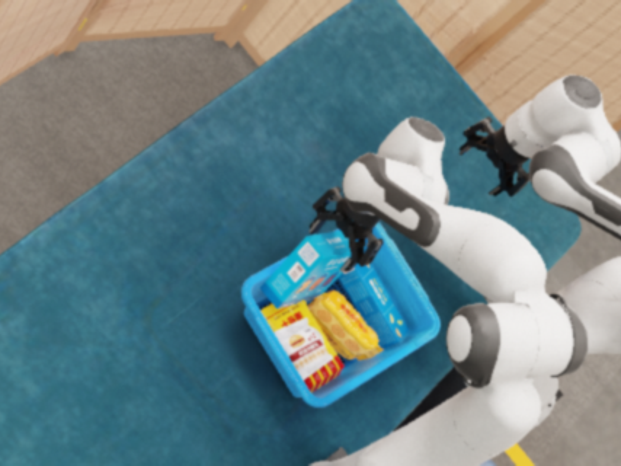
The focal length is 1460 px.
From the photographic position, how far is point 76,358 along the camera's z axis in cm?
252.8

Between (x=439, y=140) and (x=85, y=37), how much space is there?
4.622 ft

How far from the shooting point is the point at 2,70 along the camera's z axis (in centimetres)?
335.1

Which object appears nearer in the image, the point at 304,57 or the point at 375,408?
the point at 375,408

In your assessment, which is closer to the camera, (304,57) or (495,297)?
(495,297)

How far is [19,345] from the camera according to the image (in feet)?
8.17

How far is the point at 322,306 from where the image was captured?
2.71 metres

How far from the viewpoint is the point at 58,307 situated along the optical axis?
2.55 metres

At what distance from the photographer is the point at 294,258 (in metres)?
2.62

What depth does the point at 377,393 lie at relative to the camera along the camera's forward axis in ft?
9.13

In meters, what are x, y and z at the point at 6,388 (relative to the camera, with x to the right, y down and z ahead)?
(-0.512, 0.261, 2.451)

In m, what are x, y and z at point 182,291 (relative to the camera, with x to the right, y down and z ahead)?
(-0.235, 0.108, 2.673)

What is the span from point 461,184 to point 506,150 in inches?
19.51

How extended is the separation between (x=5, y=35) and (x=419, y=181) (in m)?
1.14

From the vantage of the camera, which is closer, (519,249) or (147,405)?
(519,249)

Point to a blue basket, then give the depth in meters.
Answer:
[429, 324], 2.783 meters

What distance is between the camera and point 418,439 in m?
2.27

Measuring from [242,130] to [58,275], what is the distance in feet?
1.68
